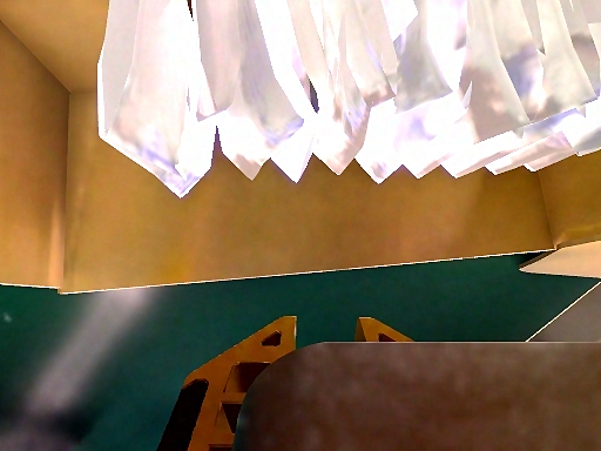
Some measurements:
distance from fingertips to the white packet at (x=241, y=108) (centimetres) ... 9
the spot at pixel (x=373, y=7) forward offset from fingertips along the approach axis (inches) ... 3
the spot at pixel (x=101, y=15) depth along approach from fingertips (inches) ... 4
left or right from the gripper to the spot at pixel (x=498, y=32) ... right
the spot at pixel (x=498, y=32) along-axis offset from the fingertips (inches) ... 3
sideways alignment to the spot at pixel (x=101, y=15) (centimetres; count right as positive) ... -9
